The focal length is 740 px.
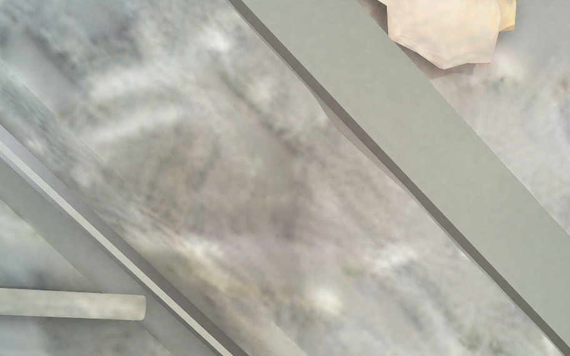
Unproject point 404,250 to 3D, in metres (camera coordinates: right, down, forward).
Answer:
(0.022, 0.013, 0.134)

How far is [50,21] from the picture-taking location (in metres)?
0.12

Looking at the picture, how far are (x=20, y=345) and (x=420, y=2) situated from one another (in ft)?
0.27

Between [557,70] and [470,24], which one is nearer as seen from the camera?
[470,24]

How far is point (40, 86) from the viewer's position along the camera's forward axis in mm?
117

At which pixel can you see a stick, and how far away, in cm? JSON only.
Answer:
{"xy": [94, 306], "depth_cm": 11.7}

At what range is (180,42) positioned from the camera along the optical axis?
0.12m

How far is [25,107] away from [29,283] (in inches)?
1.14

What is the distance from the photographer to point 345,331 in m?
0.13

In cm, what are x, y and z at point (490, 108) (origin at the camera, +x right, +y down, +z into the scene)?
(3.8, -1.3, 13.7)

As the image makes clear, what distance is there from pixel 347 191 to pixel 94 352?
0.169 ft

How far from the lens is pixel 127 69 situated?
0.397 ft

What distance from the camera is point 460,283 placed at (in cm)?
13.7

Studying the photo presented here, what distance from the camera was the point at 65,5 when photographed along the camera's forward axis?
4.62 inches

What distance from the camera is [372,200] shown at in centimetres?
13.5

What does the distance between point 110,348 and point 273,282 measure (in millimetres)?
29
